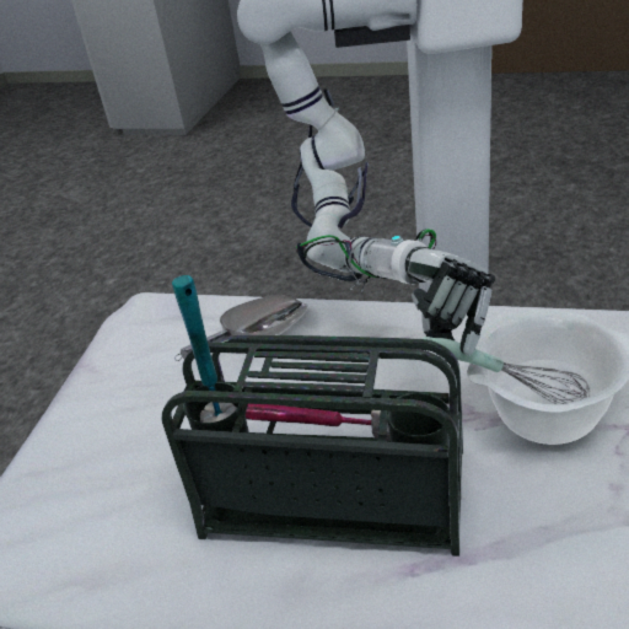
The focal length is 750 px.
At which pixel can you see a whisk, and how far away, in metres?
[490, 359], 1.014 metres

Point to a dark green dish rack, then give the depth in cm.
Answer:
[424, 485], 89.0 cm

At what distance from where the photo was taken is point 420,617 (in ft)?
2.913

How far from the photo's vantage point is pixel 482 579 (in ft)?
3.010

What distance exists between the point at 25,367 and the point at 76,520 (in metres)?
1.605

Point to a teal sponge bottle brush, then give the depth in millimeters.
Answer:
(192, 305), 835 millimeters

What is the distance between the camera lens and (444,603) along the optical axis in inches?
35.35

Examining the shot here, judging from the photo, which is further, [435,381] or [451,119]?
[451,119]

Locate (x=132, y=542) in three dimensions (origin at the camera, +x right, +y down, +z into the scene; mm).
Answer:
(-249, 311, 1028)

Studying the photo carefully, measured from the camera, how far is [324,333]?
134.2cm

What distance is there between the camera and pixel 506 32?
120.6 centimetres

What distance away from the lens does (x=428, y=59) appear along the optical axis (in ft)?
4.442

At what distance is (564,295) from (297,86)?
154.0cm

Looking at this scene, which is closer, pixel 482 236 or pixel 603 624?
pixel 603 624

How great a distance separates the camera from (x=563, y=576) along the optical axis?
0.907m

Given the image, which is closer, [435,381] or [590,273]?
[435,381]

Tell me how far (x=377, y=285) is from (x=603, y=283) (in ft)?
2.484

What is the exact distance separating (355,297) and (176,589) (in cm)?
174.3

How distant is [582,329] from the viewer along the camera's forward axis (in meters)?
1.084

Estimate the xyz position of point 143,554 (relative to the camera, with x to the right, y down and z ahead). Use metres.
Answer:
(-0.230, 0.322, 1.009)
